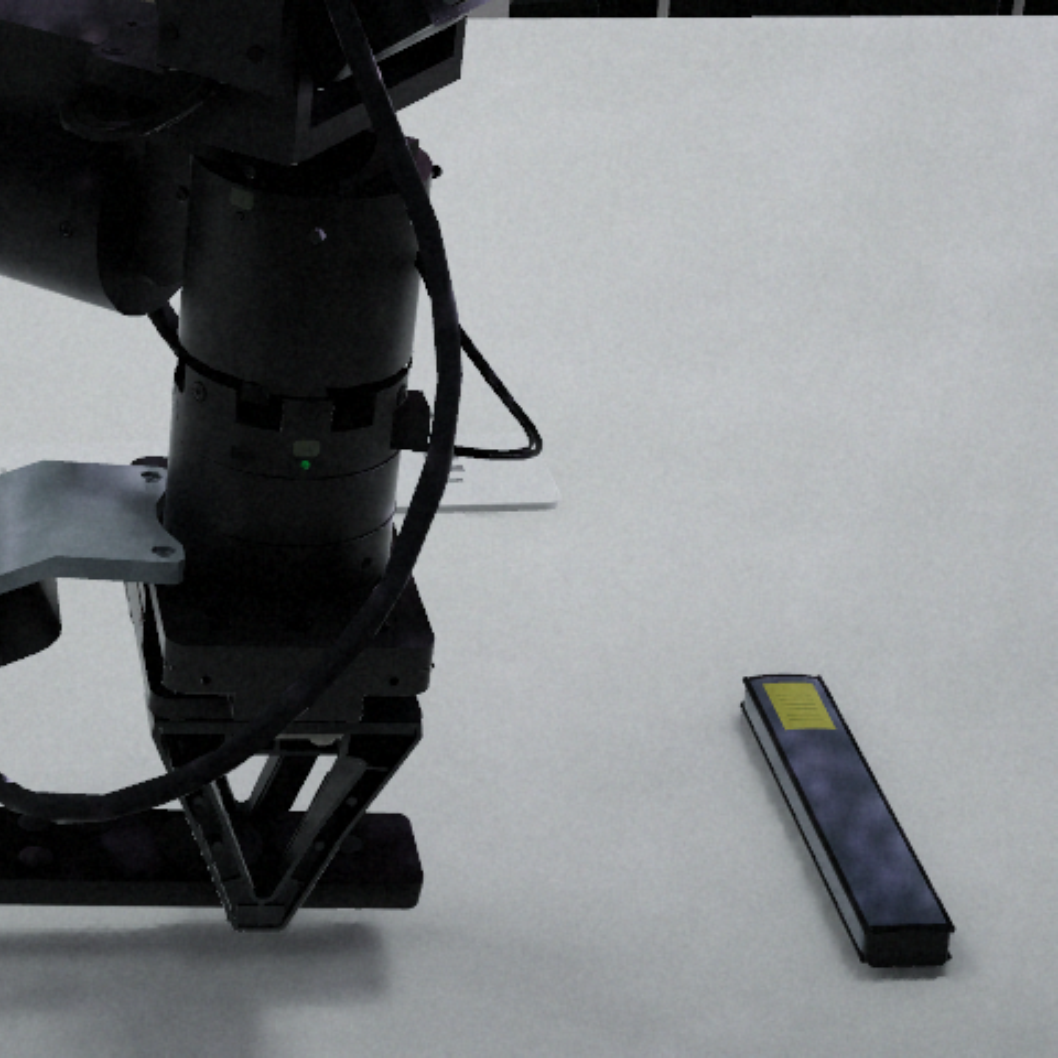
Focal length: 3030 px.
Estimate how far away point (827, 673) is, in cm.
95.3
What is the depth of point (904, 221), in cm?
133.3
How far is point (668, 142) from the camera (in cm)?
142.4
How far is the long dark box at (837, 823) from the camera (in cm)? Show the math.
Real size ≈ 2.7 cm
Opposite edges: (804, 840), (885, 799)
Size in the image = √((885 - 804)² + (840 - 799)²) = 91 px
Depth = focal length · real size / size in the image = 3030 · 2.7 / 91 = 89.9 cm
